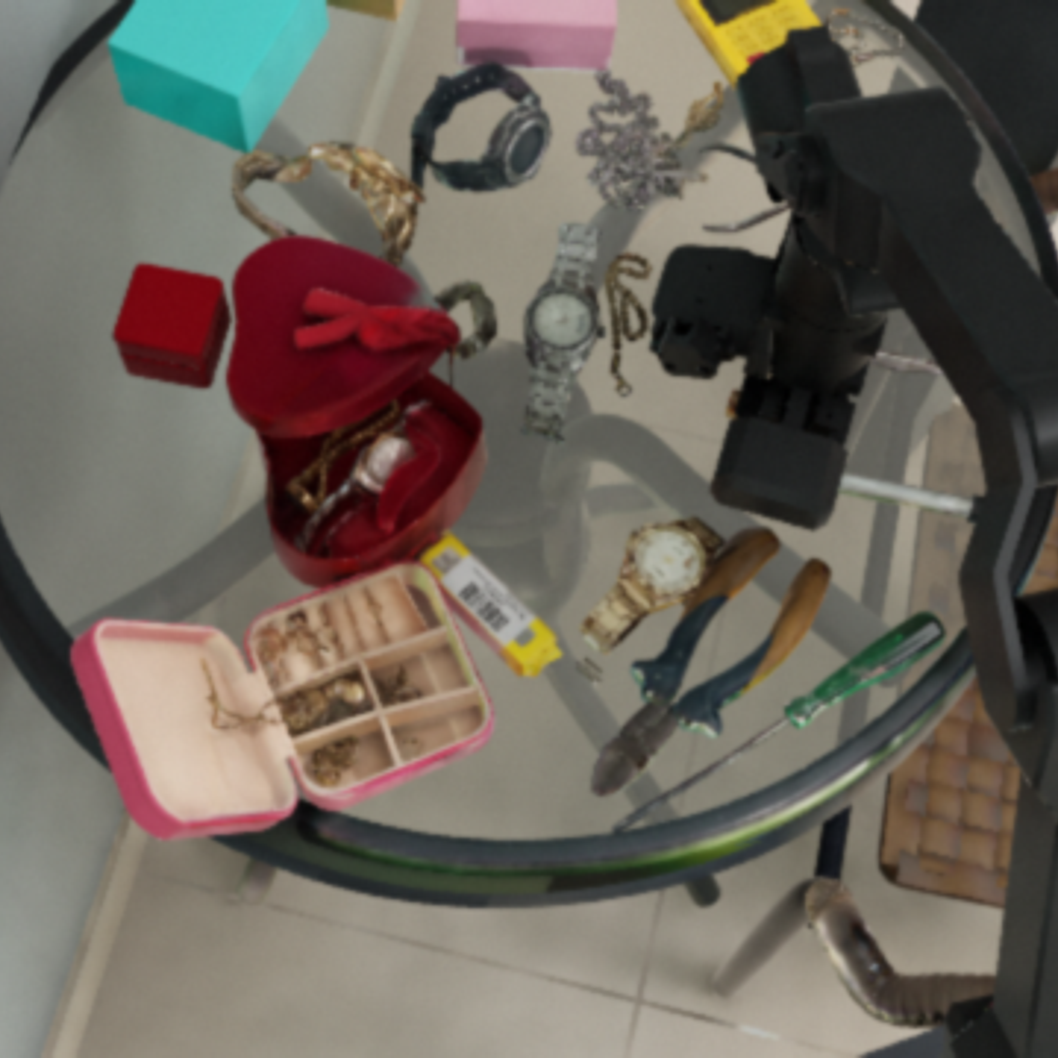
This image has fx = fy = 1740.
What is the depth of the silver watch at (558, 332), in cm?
101.0
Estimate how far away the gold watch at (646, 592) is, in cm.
101.1
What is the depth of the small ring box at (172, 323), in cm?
100.1
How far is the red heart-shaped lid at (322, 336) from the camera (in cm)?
97.0
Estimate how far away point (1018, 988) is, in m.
0.71
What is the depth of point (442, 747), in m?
0.91
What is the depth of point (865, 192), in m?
0.71
